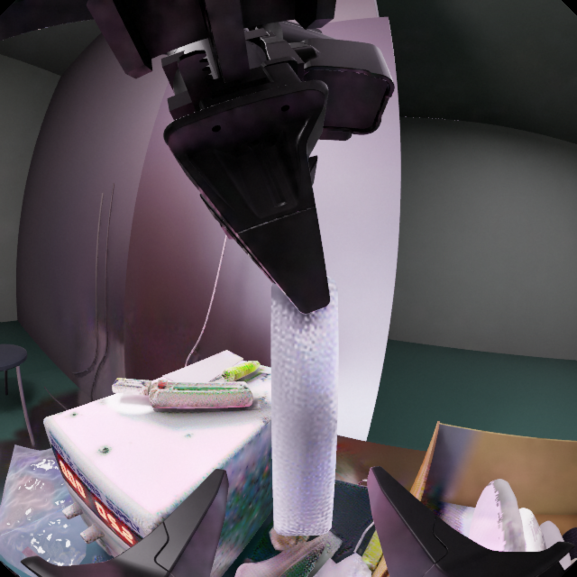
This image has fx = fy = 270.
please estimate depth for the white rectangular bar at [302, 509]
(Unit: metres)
0.086 m.
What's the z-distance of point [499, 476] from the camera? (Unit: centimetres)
19.0 cm.
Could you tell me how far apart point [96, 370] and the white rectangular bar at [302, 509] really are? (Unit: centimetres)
135.6 cm.
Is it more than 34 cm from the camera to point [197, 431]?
No.
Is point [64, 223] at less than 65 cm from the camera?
No.
